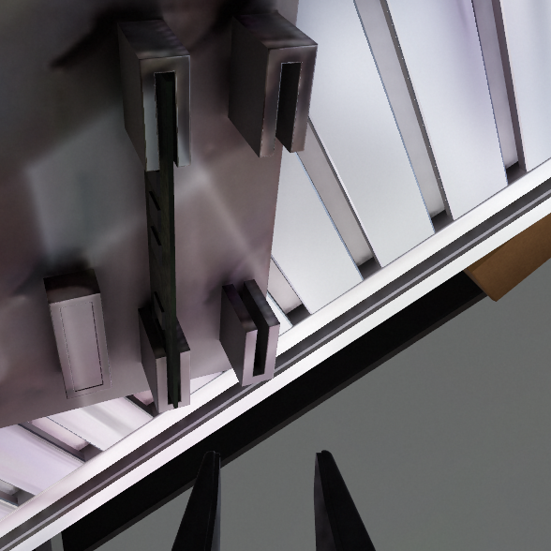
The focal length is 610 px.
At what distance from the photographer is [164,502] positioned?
5.487 feet

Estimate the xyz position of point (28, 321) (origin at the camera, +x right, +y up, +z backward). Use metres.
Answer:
(-0.091, -0.017, -0.223)

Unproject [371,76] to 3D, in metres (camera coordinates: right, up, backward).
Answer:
(0.035, 0.072, -0.221)

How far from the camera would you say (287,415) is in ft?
5.447

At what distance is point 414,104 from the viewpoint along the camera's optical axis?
241 mm

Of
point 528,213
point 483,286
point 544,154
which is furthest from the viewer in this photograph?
point 483,286

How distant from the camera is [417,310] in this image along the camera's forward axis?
168.5 cm

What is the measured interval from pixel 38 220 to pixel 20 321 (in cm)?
4.5

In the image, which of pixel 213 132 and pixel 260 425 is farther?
pixel 260 425

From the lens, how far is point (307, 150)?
9.48 inches

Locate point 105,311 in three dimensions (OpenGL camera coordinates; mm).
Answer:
(-66, -14, -235)

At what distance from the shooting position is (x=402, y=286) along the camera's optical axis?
0.314m

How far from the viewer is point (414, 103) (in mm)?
240

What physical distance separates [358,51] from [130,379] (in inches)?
6.39

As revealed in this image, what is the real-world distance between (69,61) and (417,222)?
17.0cm

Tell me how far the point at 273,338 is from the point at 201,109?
0.307ft

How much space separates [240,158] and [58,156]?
0.204 feet

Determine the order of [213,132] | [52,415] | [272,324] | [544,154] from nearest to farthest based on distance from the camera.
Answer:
[213,132] < [272,324] < [52,415] < [544,154]

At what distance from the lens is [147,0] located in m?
0.168

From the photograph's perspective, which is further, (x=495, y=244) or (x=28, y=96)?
(x=495, y=244)

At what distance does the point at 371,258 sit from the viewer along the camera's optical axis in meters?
0.299

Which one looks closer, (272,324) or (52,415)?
(272,324)
